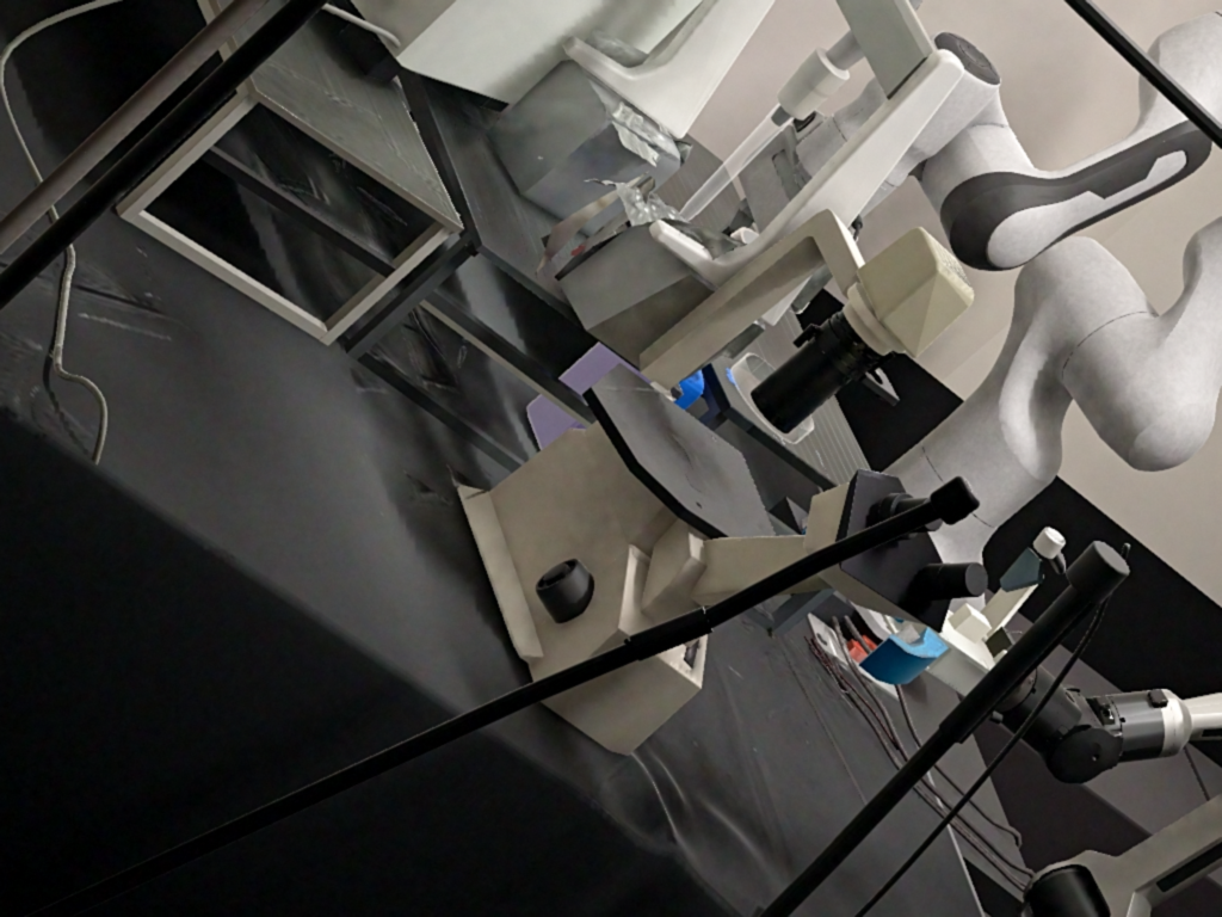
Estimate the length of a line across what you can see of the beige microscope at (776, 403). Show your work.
Actual span ≈ 44.5 cm
Edges: (478, 548), (962, 313)
Span in pixels = √((962 - 478)² + (548 - 313)²) = 538 px
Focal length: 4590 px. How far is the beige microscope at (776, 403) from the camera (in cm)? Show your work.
Depth = focal length × actual span / span in pixels = 4590 × 44.5 / 538 = 379.7 cm
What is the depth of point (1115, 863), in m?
3.961
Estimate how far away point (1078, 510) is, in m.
5.018
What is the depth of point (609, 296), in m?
3.802
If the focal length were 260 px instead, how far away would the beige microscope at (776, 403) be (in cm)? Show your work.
Depth = focal length × actual span / span in pixels = 260 × 44.5 / 538 = 21.5 cm
